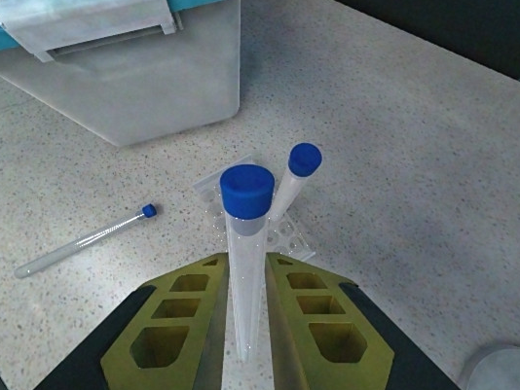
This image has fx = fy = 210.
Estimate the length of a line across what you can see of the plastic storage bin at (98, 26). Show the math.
True span ≈ 19.0 cm
Opposite edges: (9, 82), (239, 36)
Span in the image = √((239 - 9)² + (82 - 36)²) = 235 px
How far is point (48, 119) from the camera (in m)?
0.312
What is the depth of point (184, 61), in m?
0.191
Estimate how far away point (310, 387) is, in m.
0.034
